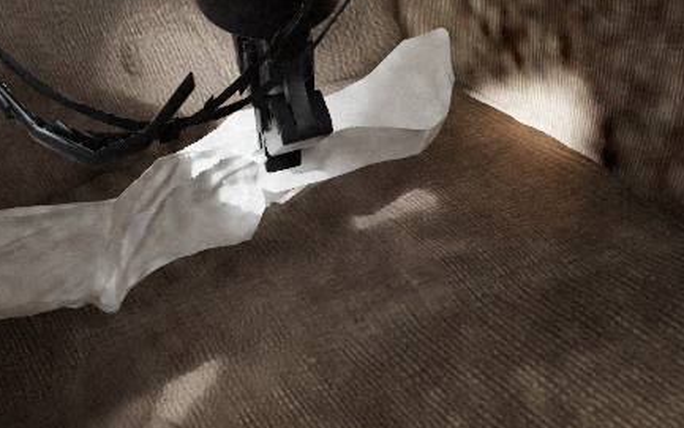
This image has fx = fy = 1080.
* **the white towel seen at [411, 78] range from camera:** 73.7 centimeters.
* **closest between point [35, 289] and point [223, 270]:** Point [35, 289].
* **more distant of point [621, 416] / point [632, 278]:** Point [632, 278].
